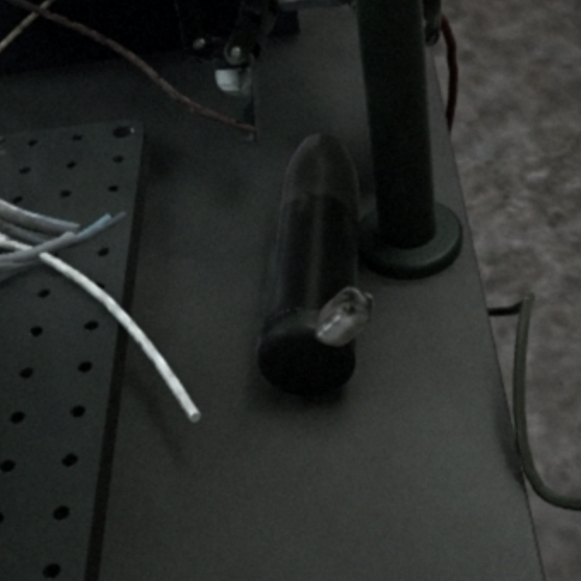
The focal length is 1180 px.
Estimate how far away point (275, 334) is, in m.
0.474
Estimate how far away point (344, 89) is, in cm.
67.9
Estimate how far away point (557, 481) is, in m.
1.619
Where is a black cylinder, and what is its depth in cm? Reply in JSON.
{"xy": [293, 351], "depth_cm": 47.6}
